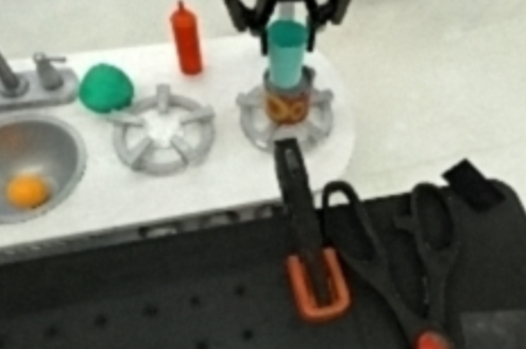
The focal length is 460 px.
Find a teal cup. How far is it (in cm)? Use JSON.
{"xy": [280, 55], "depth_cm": 52.2}
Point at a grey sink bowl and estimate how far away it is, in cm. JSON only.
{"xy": [14, 141], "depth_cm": 63.9}
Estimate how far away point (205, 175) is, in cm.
60.7
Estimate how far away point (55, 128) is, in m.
0.629
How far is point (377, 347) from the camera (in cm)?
26.9
